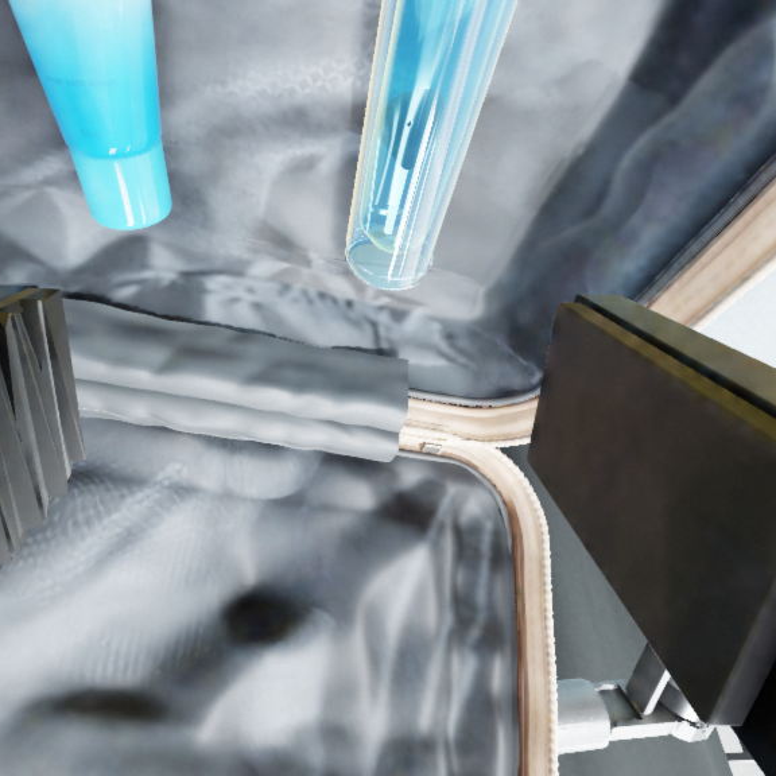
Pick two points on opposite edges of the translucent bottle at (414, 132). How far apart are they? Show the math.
Actual size: about 3.5 cm
Opposite edges: (365, 117), (467, 150)
Size in the image = sqrt((467 - 365)^2 + (150 - 117)^2) = 107 px
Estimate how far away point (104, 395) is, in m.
0.21
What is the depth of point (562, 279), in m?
0.22
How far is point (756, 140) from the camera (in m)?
0.15
